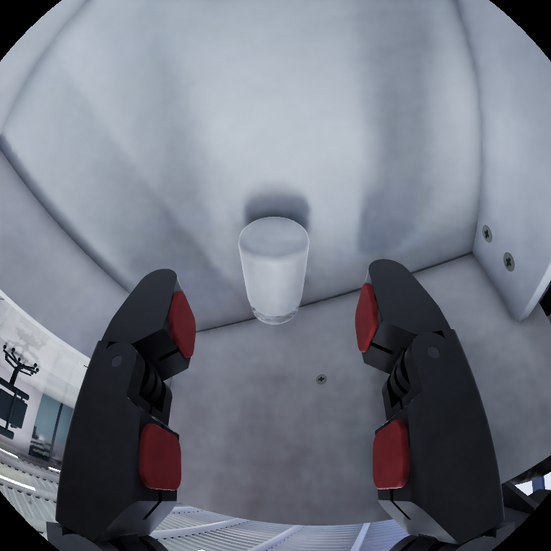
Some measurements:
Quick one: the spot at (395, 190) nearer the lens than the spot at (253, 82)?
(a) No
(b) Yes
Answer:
(a)
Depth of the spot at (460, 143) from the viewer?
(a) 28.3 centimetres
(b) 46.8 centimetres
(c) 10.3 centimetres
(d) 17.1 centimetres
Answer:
(c)
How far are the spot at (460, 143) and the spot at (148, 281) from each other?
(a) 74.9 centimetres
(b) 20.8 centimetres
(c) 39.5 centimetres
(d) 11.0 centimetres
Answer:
(b)
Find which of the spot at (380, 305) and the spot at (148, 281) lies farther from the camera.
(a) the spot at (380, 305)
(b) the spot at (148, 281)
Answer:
(b)
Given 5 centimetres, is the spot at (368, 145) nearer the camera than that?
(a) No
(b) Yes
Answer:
(a)
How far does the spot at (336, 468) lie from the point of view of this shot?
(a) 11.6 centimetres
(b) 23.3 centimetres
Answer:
(a)
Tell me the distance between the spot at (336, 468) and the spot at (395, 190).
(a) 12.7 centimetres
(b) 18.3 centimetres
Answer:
(b)
